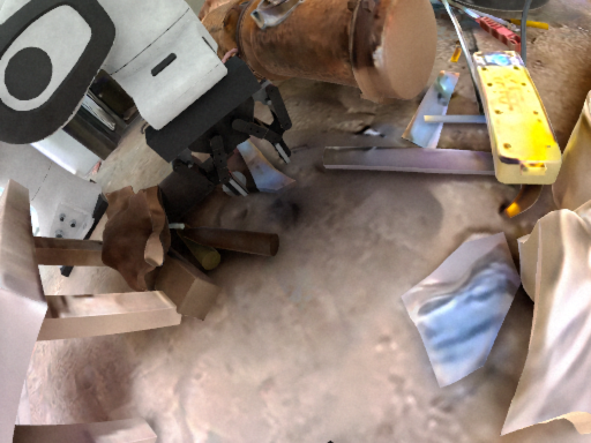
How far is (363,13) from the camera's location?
0.744ft

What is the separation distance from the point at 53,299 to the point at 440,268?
0.35 metres

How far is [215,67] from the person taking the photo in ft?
0.54

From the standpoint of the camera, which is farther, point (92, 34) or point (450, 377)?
point (450, 377)

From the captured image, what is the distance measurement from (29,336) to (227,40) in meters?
0.45

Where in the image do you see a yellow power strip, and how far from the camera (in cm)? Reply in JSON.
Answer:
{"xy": [500, 74], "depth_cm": 23.4}

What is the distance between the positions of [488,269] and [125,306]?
0.33m

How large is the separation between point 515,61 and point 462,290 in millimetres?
265

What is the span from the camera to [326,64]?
30.5 centimetres

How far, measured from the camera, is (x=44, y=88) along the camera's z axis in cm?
11.6

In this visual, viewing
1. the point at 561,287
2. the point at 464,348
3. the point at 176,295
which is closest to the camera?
the point at 561,287

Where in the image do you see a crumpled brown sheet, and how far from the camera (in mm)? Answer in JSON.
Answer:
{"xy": [134, 249], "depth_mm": 307}

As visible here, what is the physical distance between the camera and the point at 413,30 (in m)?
0.25

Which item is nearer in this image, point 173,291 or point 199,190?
point 173,291

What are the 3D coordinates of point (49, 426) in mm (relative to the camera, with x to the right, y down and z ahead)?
(-264, 220, 178)

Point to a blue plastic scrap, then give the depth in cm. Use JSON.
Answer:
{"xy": [454, 293], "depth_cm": 20.4}

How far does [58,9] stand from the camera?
0.10 metres

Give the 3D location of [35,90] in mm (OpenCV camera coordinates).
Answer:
(-153, -77, 112)

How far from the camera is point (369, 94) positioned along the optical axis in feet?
0.96

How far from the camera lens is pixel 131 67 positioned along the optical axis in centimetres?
17.2
